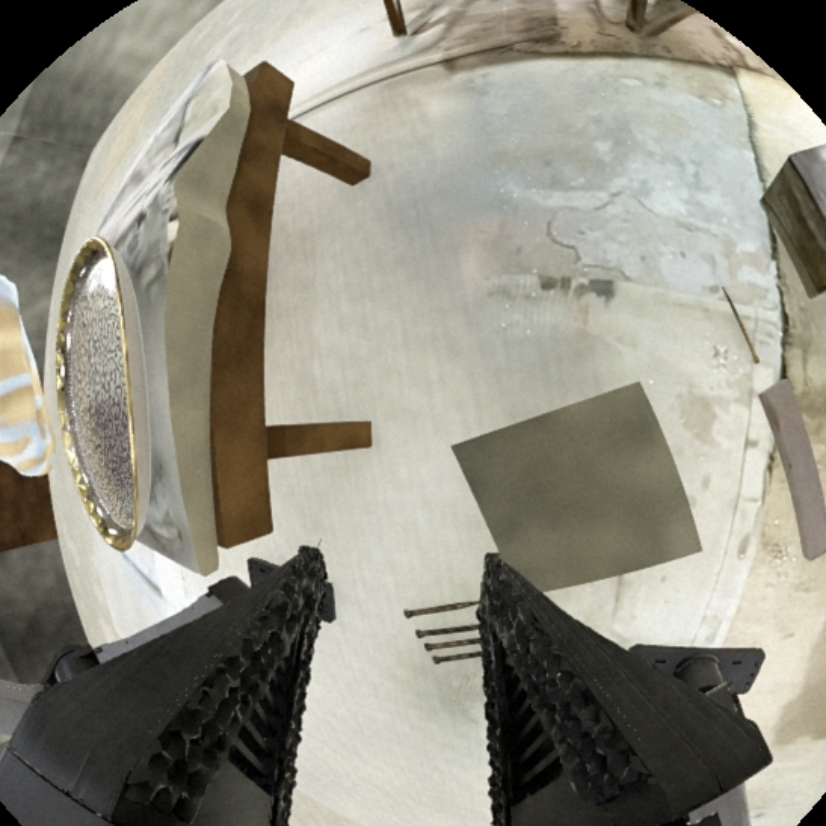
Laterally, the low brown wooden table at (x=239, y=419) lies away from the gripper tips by 0.14 m to the left.
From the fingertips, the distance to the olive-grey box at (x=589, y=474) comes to 0.25 m.
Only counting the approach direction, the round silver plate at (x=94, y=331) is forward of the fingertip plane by 0.21 m.
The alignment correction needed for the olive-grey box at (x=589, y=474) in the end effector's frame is 0.15 m to the right and 0.07 m down.
